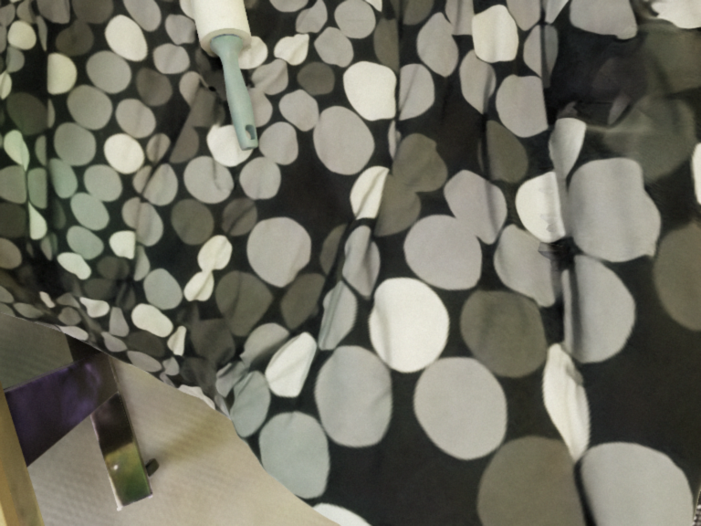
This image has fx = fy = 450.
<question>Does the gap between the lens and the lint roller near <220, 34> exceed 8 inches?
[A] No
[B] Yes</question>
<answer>[B]</answer>
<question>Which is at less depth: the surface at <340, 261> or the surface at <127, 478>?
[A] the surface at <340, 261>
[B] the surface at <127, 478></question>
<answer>[A]</answer>
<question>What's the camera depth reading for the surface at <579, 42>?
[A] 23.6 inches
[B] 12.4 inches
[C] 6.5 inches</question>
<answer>[A]</answer>
